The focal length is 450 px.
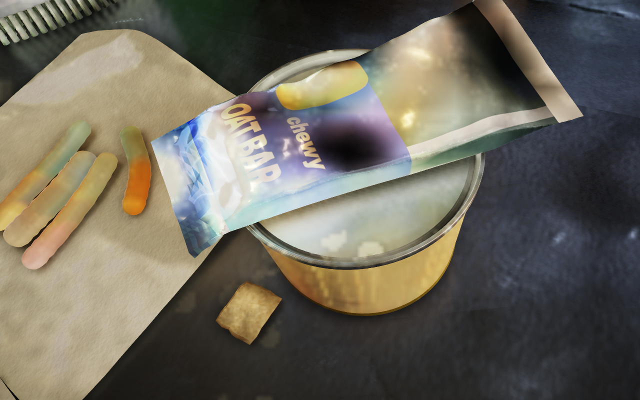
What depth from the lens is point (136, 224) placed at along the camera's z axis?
21.0 centimetres

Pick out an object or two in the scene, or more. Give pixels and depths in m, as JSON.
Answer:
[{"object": "cereal square", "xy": [245, 323], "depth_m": 0.181}, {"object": "packet", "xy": [230, 161], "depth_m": 0.130}, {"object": "white brush", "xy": [18, 7], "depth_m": 0.267}]

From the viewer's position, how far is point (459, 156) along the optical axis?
0.426 ft

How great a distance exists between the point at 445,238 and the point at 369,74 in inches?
2.19

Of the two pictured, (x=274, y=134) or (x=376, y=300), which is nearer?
(x=274, y=134)

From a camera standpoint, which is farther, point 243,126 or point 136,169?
point 136,169

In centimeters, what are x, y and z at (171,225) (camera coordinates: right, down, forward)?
(-6.8, 1.2, 20.7)

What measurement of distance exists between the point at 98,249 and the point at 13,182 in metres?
0.070

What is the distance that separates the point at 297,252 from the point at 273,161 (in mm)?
28

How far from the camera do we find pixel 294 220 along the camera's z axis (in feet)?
0.455

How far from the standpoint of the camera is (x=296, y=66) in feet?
0.546

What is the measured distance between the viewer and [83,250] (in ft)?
0.680

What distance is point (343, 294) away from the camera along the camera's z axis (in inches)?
6.14

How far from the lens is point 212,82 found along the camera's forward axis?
0.237m

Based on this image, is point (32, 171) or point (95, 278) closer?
point (95, 278)

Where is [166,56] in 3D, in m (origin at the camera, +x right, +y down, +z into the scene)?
(-0.086, -0.081, 0.252)

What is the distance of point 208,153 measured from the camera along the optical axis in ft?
0.450

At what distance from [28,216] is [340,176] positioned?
168mm
